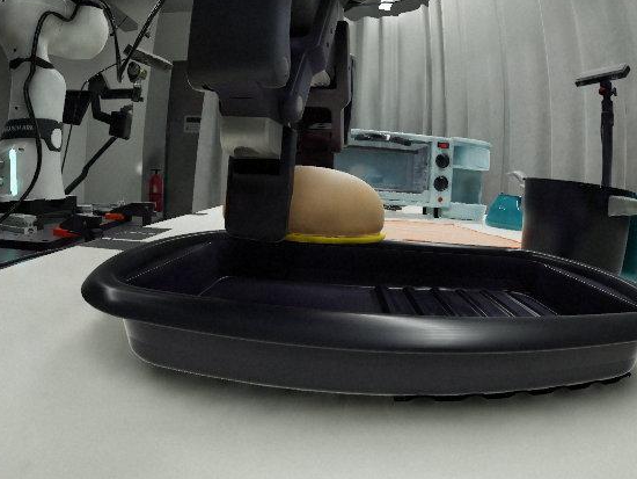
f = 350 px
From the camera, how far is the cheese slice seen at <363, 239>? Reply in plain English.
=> Approximately 12.1 cm.
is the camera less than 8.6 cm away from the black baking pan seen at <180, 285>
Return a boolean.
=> false
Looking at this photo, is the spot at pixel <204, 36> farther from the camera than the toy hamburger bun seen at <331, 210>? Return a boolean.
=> false
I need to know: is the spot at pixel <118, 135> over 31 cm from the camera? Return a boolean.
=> true
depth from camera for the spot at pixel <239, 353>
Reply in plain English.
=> I'd say 9.5 cm.
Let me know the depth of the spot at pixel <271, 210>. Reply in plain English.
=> Maybe 10.9 cm.
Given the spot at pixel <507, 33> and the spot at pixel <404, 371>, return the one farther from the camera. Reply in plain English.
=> Looks like the spot at pixel <507, 33>.
